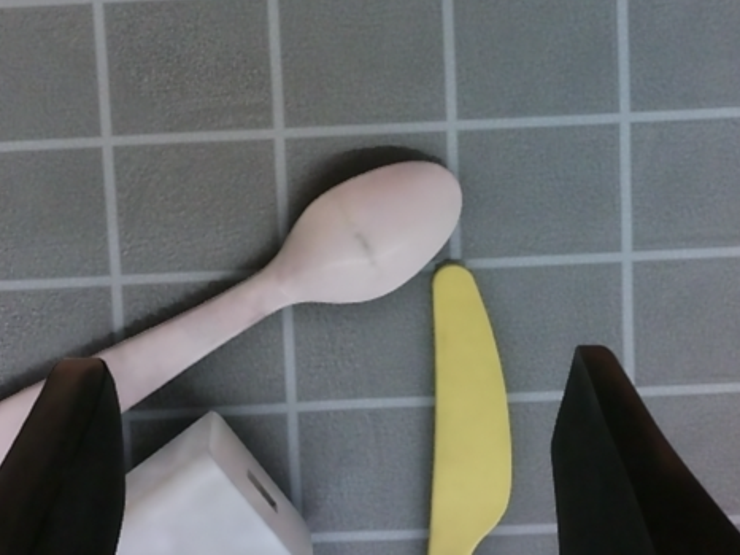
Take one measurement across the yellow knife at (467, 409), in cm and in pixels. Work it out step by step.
True size ≈ 2.0 cm
Edges: (435, 409), (507, 411)
Size in the image = √((507 − 435)² + (411 − 409)²) = 72 px
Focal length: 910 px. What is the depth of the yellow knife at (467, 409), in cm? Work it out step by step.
Depth = focal length × true size ÷ size in the image = 910 × 2.0 ÷ 72 = 25.3 cm
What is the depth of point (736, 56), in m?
0.25
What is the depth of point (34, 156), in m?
0.25
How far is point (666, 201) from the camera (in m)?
0.25
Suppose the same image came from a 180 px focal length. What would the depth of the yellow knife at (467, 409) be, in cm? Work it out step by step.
Depth = focal length × true size ÷ size in the image = 180 × 2.0 ÷ 72 = 5.0 cm
